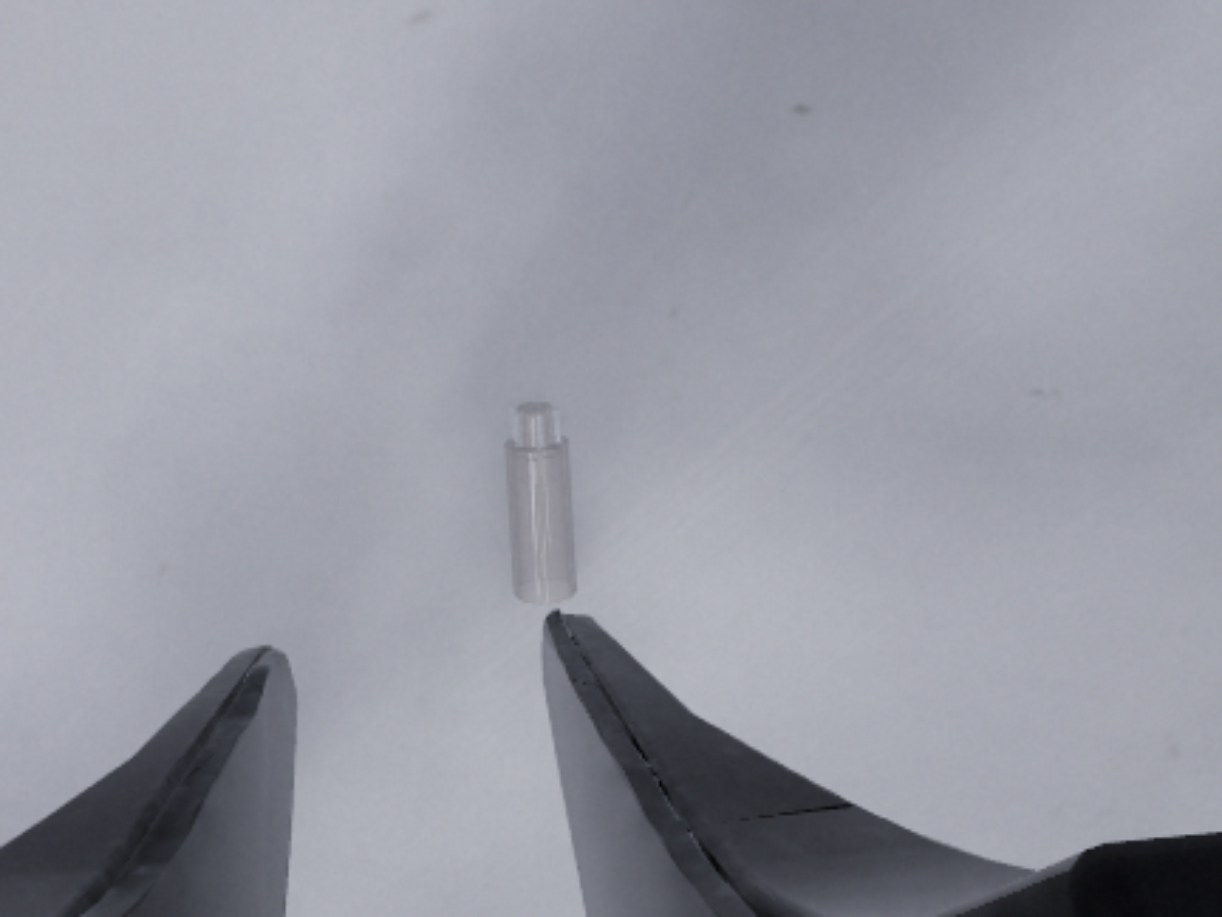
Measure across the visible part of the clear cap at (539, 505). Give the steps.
Real size ≈ 3.1 cm
Edge pixels: (534, 402), (545, 602)
Size in pixels = √((545 − 534)² + (602 − 402)²) = 200 px
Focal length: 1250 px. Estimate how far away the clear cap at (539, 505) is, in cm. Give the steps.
Distance from the camera = focal length × real size ÷ size in pixels = 1250 × 3.1 ÷ 200 = 19.4 cm
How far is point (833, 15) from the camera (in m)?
0.174
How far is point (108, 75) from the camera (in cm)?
18.2
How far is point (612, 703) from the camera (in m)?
0.113
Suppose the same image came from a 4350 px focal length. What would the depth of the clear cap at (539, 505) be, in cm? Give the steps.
Distance from the camera = focal length × real size ÷ size in pixels = 4350 × 3.1 ÷ 200 = 67.4 cm
